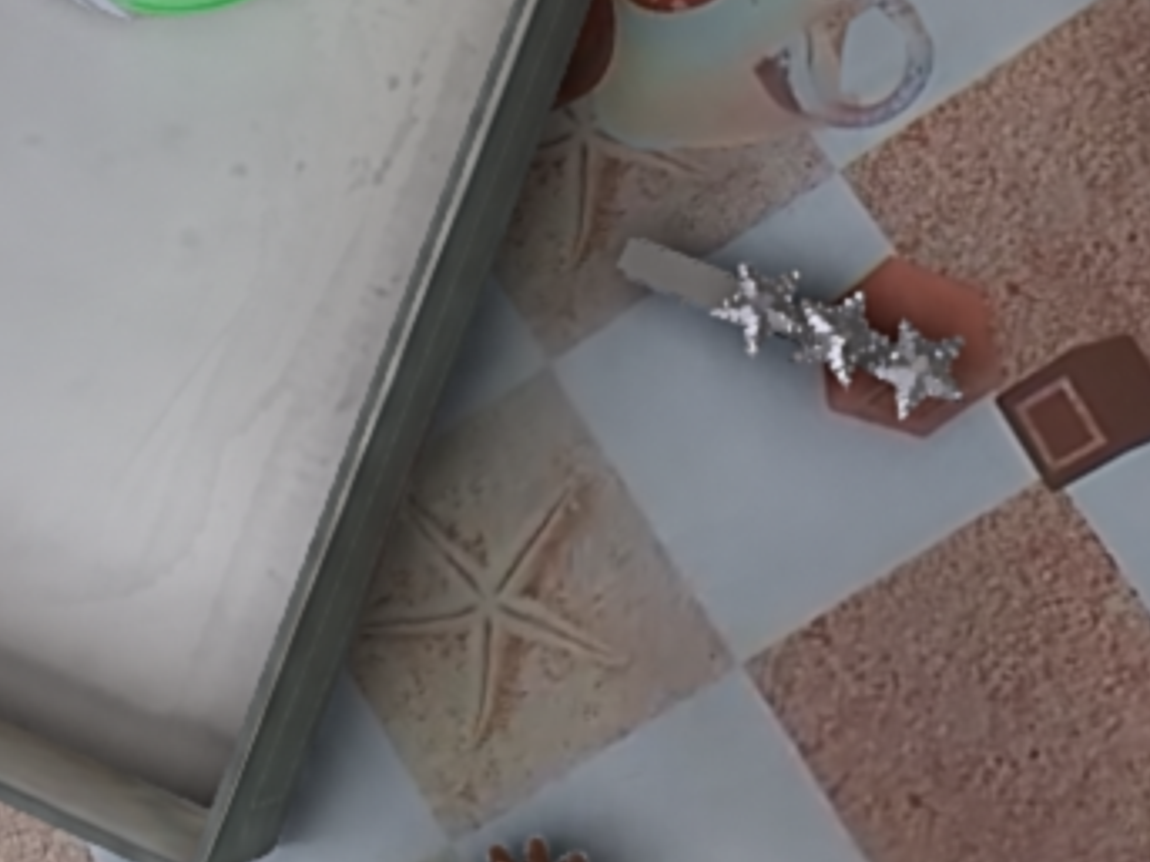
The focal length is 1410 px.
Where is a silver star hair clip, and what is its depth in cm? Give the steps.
Pixel: (829, 343)
Opposite edges: (627, 245), (954, 387)
Apparent size = sqrt((954 - 627)**2 + (387 - 245)**2) = 357 px
Physical size ~ 6.5 cm
Distance from the camera = focal length * physical size / apparent size = 1410 * 6.5 / 357 = 25.7 cm
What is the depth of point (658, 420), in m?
0.269
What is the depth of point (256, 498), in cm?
28.1
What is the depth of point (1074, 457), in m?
0.252
